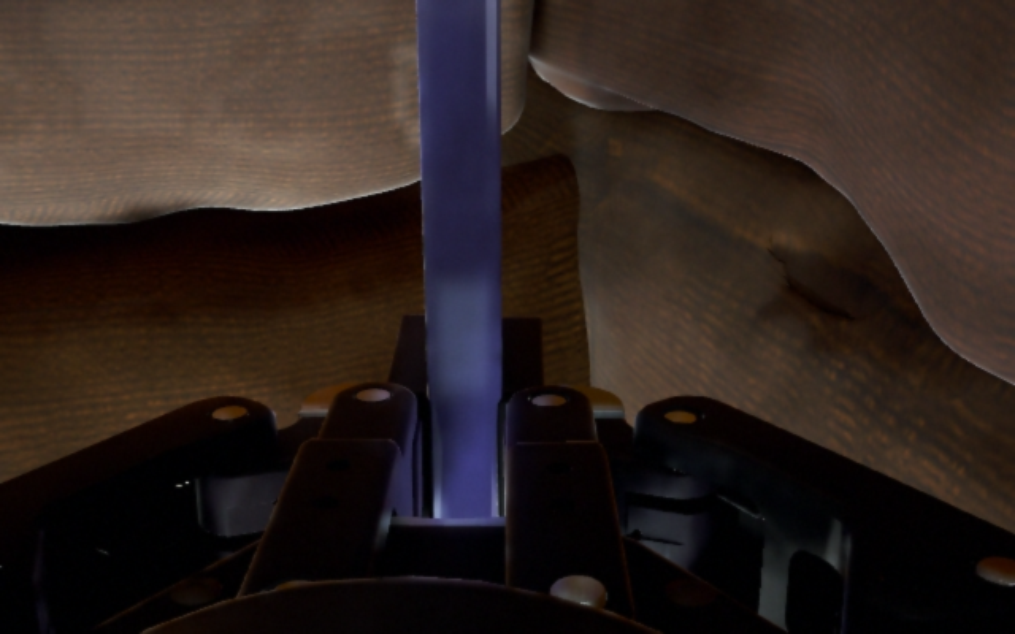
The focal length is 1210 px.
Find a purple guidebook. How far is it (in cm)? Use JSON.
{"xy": [454, 224], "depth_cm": 16.4}
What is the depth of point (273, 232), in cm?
40.9
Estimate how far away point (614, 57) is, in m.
0.37
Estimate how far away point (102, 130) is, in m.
0.34
